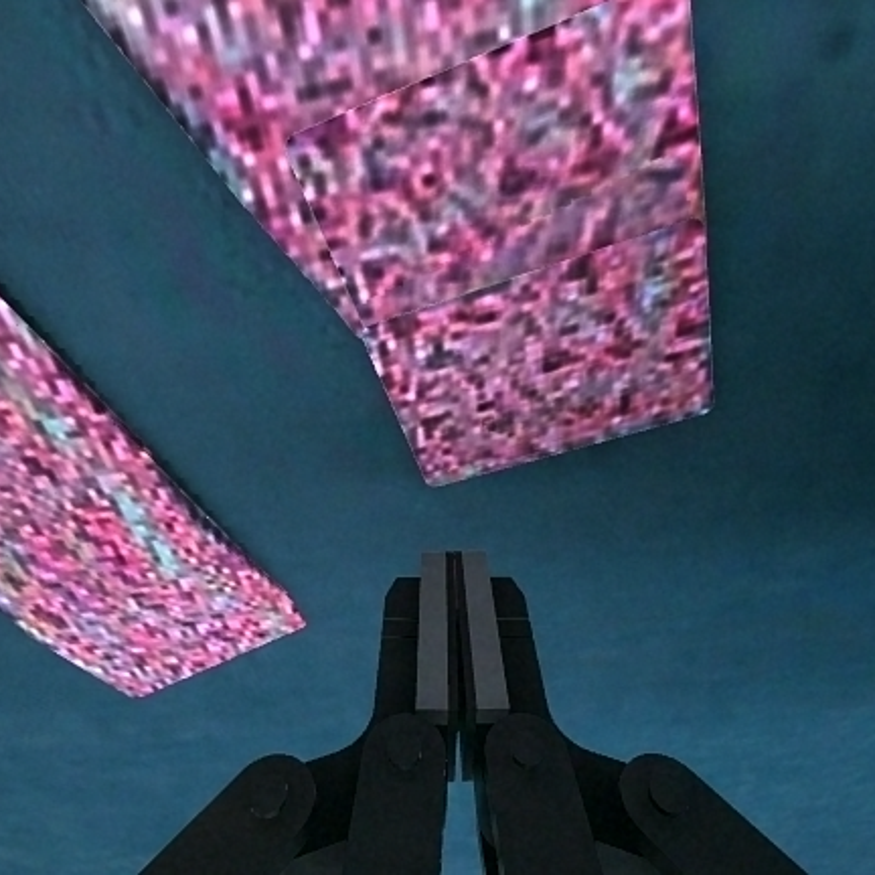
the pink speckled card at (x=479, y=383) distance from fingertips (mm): 62
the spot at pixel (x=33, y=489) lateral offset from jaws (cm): 12.7 to the left
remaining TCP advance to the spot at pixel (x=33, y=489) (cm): 5.7
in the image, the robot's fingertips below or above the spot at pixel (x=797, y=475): below
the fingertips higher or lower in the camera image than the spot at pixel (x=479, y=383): lower
